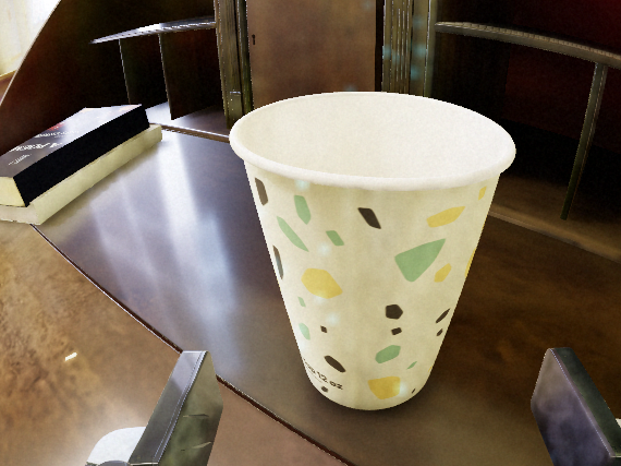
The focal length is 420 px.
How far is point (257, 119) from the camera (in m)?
0.137
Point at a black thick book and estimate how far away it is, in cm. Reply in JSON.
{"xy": [23, 169], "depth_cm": 27.7}
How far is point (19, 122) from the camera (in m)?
0.479
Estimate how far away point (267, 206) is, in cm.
11.7
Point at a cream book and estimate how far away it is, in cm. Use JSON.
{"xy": [123, 153], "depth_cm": 38.8}
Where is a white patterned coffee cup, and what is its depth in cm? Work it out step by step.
Position in the image: (384, 293)
Endpoints: (275, 274), (491, 201)
Span in pixels = √((491 − 275)² + (274 − 201)²) = 228 px
Real span ≈ 7.1 cm
Distance = focal length × real span ÷ span in pixels = 420 × 7.1 ÷ 228 = 13.1 cm
